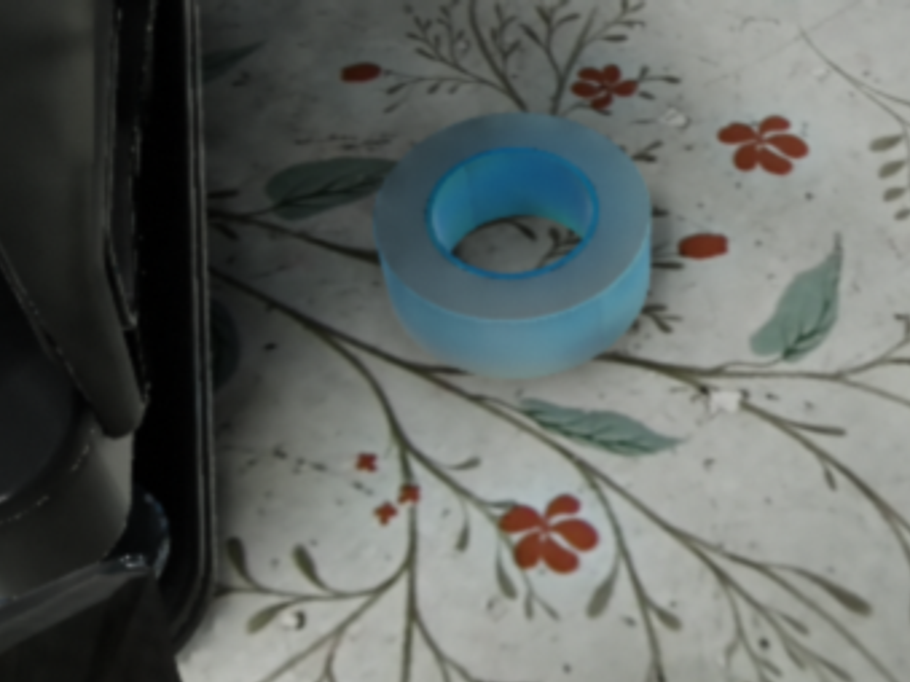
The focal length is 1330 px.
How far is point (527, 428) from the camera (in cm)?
23.0
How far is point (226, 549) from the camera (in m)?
0.216
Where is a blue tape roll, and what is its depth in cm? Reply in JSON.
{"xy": [530, 307], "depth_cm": 22.1}
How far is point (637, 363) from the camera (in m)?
0.237
